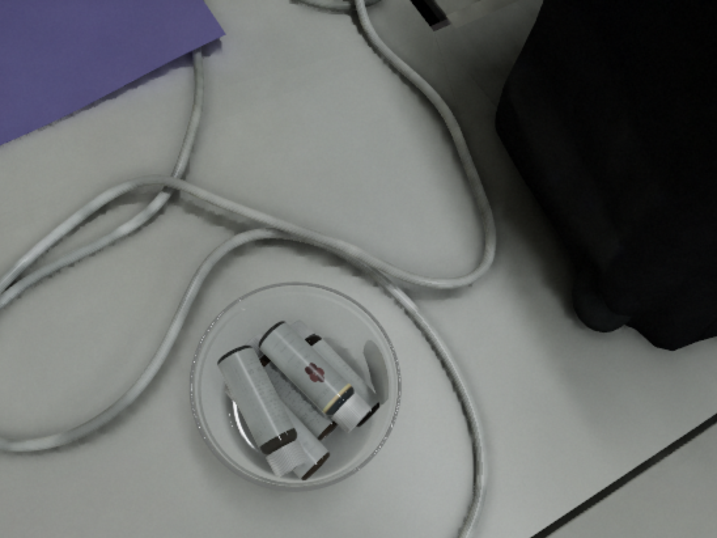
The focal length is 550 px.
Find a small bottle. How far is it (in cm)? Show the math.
Position in the image: (304, 367)
Edge pixels: (268, 330), (359, 421)
Apparent span = sqrt((359 - 268)^2 + (421 - 330)^2) = 129 px
Physical span: about 7.7 cm
Distance from the camera = focal length * physical span / apparent span = 550 * 7.7 / 129 = 32.8 cm
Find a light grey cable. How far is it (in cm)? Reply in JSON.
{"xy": [170, 182], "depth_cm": 38.4}
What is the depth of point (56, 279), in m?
0.388
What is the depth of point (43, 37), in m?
0.450
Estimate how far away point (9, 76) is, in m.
0.437
